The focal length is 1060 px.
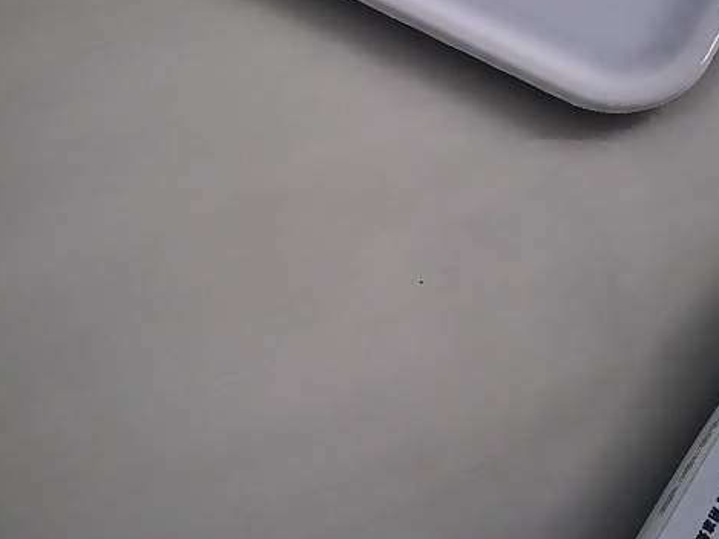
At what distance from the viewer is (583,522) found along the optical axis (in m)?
0.290

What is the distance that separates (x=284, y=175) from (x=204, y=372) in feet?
0.215

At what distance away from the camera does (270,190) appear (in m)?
0.328

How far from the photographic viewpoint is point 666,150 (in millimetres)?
320

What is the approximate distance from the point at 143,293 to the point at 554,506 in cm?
13.5

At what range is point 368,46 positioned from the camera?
340 millimetres

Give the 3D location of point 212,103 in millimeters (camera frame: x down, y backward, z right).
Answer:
(-53, -339, -47)

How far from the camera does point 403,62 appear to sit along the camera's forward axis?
13.28 inches

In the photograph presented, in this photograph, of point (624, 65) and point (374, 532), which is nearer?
point (374, 532)

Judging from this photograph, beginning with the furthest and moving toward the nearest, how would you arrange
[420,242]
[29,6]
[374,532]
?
[29,6] → [420,242] → [374,532]

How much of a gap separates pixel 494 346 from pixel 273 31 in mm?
126

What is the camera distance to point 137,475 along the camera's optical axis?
30.5 cm

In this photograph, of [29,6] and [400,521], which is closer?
[400,521]

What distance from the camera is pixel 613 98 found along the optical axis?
313 millimetres

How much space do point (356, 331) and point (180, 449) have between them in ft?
0.198

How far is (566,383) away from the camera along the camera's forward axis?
0.302 metres

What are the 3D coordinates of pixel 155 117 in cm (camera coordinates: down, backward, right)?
(-4.9, -33.9, -6.5)

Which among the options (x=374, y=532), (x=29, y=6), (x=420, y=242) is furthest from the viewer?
(x=29, y=6)

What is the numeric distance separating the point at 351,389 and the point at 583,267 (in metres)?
0.077

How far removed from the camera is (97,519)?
303 millimetres

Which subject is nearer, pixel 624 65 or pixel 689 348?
pixel 689 348

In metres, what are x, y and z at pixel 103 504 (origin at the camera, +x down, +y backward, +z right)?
(0.066, -0.304, -0.072)

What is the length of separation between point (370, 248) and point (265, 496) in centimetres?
7.8
